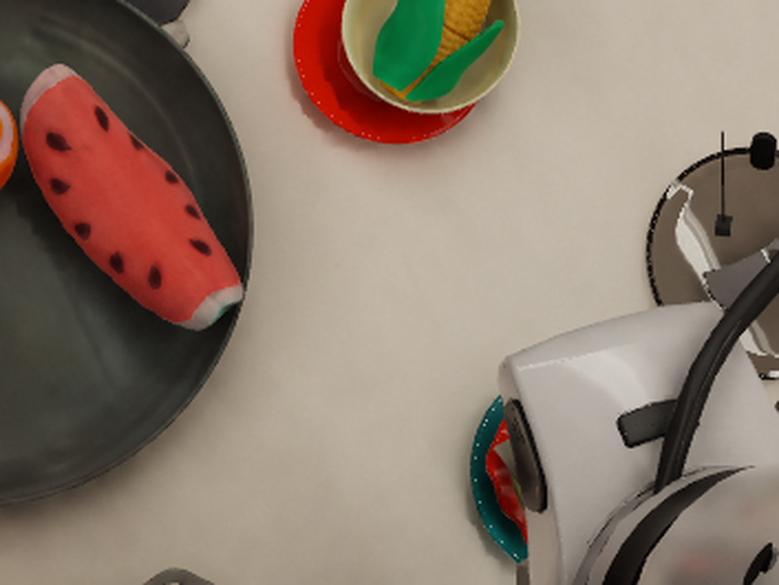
Width of the watermelon slice seen at (87,175) please.
=> Close to 0.054 m.
What's the end-to-end length of the watermelon slice seen at (87,175)?
=> Roughly 0.129 m at its longest.
